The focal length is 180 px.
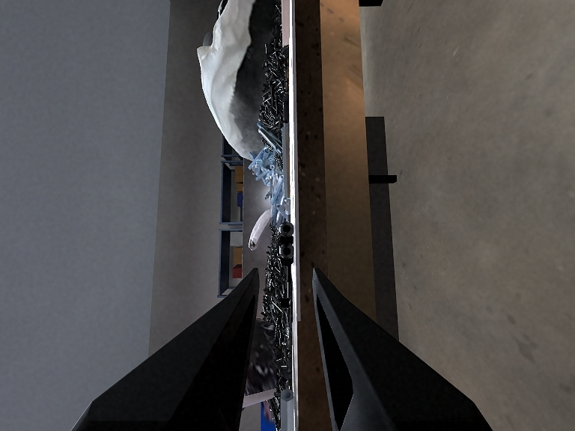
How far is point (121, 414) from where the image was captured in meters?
0.033

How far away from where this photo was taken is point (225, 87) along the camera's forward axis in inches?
22.51

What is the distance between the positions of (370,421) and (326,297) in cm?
3.6

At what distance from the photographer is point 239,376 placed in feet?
0.248

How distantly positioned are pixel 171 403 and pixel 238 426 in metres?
0.060

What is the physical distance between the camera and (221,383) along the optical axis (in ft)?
0.243

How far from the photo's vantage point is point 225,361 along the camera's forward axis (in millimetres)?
79

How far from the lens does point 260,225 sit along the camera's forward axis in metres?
0.907

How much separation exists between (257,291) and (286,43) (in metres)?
0.473

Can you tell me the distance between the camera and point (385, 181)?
1.156 meters

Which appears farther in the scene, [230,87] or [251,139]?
[251,139]

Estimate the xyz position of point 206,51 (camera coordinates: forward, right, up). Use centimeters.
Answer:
(52.1, -24.1, 48.8)

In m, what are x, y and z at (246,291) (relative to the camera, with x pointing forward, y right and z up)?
(0.079, -0.018, -0.034)

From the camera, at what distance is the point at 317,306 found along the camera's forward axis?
0.094 meters

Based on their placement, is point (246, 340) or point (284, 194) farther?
point (284, 194)

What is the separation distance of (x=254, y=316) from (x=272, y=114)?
0.638m

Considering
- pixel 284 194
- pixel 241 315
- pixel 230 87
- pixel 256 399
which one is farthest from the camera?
pixel 230 87

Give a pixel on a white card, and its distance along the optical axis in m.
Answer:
(297, 289), 0.116 m
